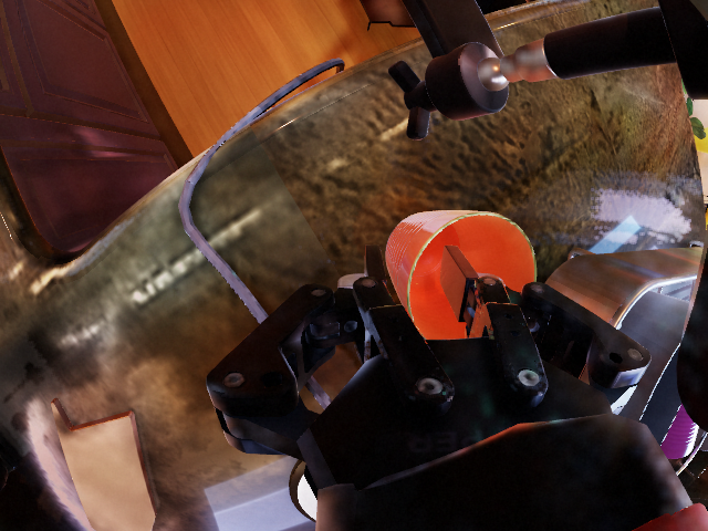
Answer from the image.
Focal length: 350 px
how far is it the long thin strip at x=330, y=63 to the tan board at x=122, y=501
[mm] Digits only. 486
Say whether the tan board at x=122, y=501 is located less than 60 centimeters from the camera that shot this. yes
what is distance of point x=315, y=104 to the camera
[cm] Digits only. 21.0
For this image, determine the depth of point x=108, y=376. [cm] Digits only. 23.4
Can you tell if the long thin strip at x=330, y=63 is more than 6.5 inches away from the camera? yes
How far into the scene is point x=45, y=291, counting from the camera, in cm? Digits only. 20.7
